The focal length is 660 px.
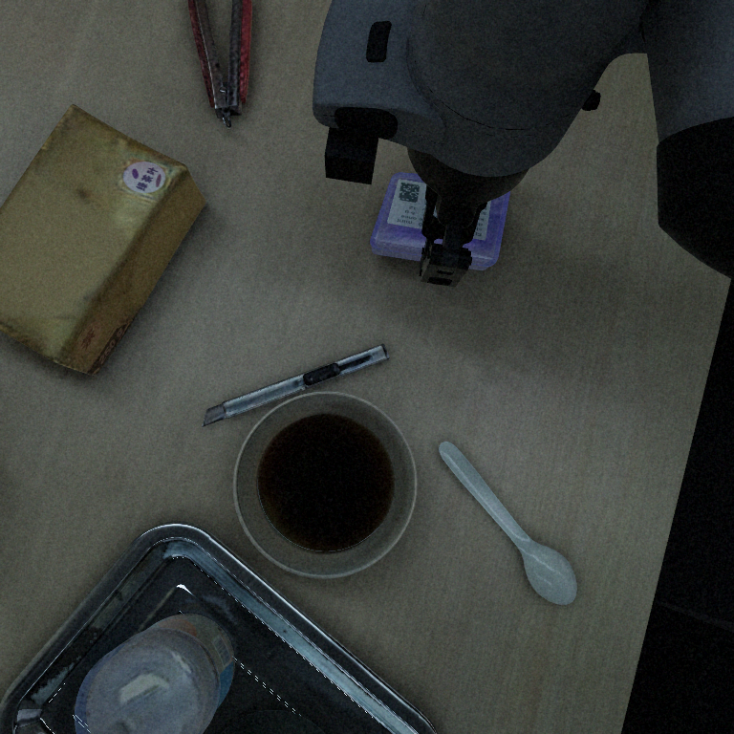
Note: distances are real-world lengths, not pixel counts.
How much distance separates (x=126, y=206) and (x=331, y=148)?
0.180 m

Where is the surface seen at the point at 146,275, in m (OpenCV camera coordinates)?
(-0.160, -0.066, 0.477)

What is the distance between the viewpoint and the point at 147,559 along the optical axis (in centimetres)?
45.5

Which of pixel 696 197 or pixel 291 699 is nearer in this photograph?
pixel 696 197

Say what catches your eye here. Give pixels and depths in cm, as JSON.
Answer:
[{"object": "silver utility knife", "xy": [279, 391], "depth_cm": 48.7}, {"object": "white bowl", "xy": [350, 487], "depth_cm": 46.1}, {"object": "gold box", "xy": [60, 253], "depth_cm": 43.3}, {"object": "white spoon", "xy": [550, 583], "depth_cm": 46.4}]

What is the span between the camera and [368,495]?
461 millimetres

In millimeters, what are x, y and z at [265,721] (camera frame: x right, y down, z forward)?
(-67, 234, 433)

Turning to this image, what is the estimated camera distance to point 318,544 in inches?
17.85

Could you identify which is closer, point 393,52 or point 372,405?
point 393,52

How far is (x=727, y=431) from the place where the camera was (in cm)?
102.2

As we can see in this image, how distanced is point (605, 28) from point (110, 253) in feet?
1.082

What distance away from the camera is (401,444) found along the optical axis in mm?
435

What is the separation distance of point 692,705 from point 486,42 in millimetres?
585

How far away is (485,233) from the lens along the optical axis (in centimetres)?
48.2

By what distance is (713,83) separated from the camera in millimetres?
214

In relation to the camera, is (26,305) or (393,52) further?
(26,305)

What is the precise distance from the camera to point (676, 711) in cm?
59.4

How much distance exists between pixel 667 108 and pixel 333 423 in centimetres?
29.8
